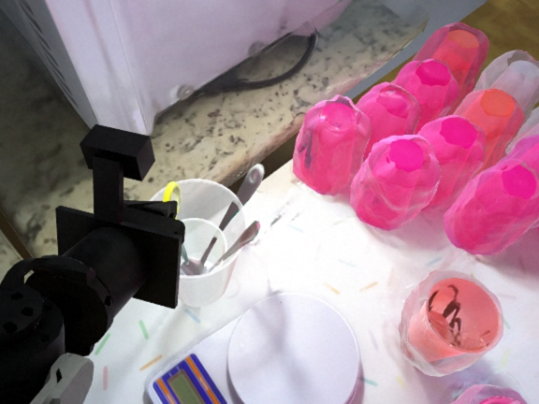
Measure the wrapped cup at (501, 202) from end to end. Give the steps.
Physical span ≈ 13.3 cm
Endpoints: (453, 244), (537, 172)
Span in the image = √((537 - 453)² + (244 - 172)²) = 111 px
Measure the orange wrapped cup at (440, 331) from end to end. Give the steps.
Physical span ≈ 12.0 cm
Endpoints: (411, 364), (483, 285)
Span in the image = √((483 - 411)² + (364 - 285)²) = 107 px
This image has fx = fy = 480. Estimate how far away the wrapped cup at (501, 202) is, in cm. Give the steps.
Depth = focal length · physical span / span in the image = 480 · 13.3 / 111 = 57.5 cm
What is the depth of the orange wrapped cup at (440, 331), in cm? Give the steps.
Depth = focal length · physical span / span in the image = 480 · 12.0 / 107 = 53.8 cm
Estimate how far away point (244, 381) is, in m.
0.503
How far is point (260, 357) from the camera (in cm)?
51.5
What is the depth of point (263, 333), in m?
0.528
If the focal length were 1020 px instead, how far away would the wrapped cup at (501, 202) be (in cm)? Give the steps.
Depth = focal length · physical span / span in the image = 1020 · 13.3 / 111 = 122.2 cm
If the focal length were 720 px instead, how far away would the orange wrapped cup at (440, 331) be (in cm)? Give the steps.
Depth = focal length · physical span / span in the image = 720 · 12.0 / 107 = 80.7 cm
